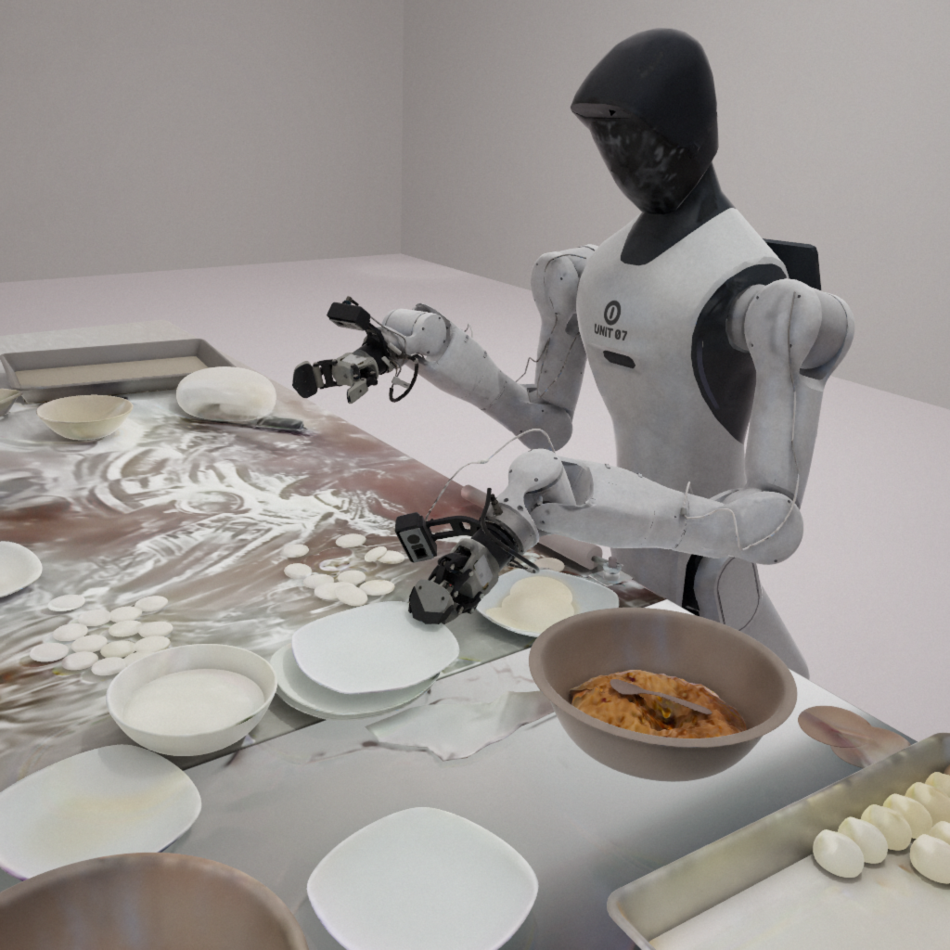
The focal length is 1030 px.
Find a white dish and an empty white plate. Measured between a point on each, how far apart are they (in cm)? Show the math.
White dish: pixel (162, 718), depth: about 109.9 cm
Empty white plate: pixel (421, 895), depth: about 91.2 cm
Difference across the image: about 30.8 cm
Depth difference = 109.9 - 91.2 = 18.7 cm
Distance = sqrt(difference across the image^2 + depth difference^2) = sqrt(30.8^2 + 18.7^2) = 36.0 cm
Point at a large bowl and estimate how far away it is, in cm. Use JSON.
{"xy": [756, 674], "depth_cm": 117.7}
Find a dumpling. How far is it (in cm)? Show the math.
Position in the image: (844, 857)
Opposite edges: (830, 871), (847, 836)
Apparent span = sqrt((847 - 830)^2 + (871 - 836)^2) = 39 px
Actual span: about 3.7 cm
Depth = focal length * actual span / apparent span = 1030 * 3.7 / 39 = 97.7 cm
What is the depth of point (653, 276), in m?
1.522
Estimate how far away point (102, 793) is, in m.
1.022
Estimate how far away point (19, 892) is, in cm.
79.5
